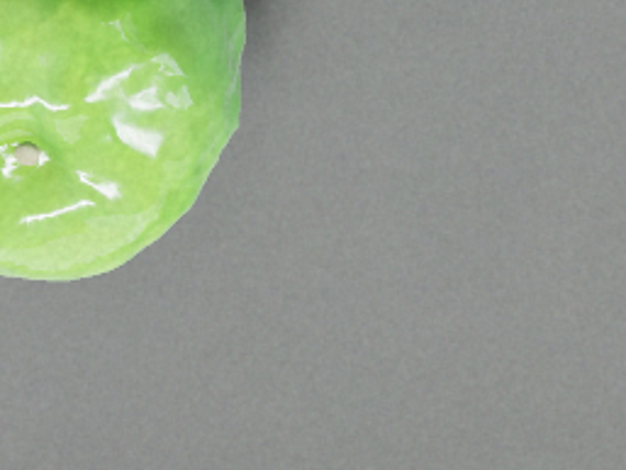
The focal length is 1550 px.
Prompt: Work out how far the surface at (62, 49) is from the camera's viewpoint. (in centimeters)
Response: 25.1 cm.

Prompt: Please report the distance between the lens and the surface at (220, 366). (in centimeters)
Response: 37.9 cm.

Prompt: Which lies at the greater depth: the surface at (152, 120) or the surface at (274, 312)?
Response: The surface at (274, 312).

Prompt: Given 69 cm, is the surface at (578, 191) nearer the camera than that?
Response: Yes.

